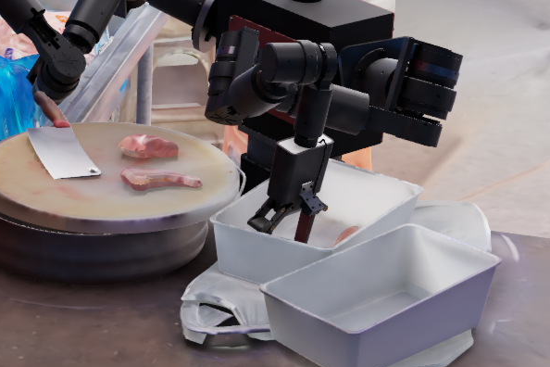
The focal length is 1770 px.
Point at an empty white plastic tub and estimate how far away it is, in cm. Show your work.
Pixel: (361, 334)
Edges: (282, 343), (493, 254)
Size in the image = √((493 − 282)² + (343 − 254)²) = 229 px
Actual size ≈ 35.5 cm
Depth = focal length × actual size ÷ size in the image = 1770 × 35.5 ÷ 229 = 274.4 cm
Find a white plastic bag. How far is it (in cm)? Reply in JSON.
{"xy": [196, 330], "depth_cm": 263.8}
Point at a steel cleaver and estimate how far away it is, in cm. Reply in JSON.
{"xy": [51, 147], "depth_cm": 300.1}
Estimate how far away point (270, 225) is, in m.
2.784
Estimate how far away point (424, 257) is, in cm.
280.6
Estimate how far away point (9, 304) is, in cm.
273.1
